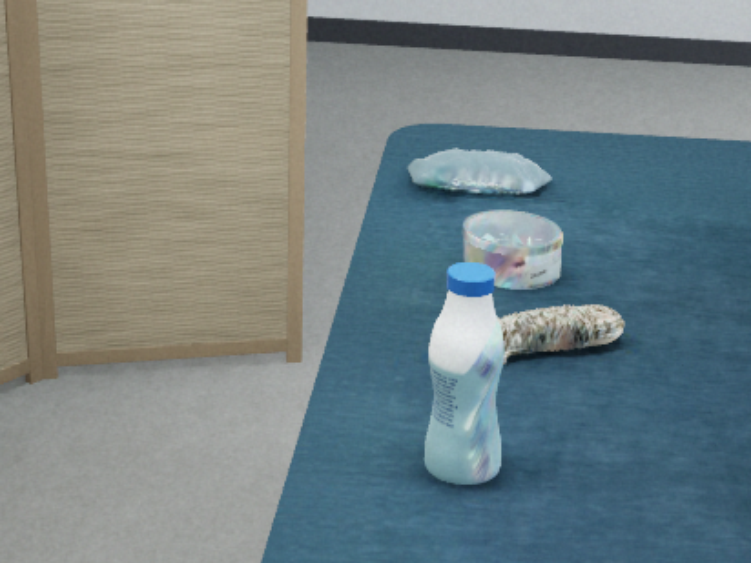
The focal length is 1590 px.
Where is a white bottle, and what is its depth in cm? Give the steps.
Pixel: (451, 359)
Edges: (434, 387), (497, 389)
Size in pixels = √((497 - 434)² + (389 - 387)²) = 63 px
Real size ≈ 5.2 cm
Depth = focal length · real size / size in pixels = 1590 · 5.2 / 63 = 131.2 cm
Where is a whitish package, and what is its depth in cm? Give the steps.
Pixel: (513, 166)
Edges: (409, 165), (552, 178)
Size in pixels = √((552 - 409)² + (178 - 165)²) = 144 px
Real size ≈ 17.8 cm
Depth = focal length · real size / size in pixels = 1590 · 17.8 / 144 = 196.5 cm
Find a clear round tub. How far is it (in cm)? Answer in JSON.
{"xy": [544, 270], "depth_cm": 171.0}
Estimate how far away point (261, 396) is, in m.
3.00
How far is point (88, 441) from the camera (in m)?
2.81
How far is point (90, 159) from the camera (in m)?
2.86
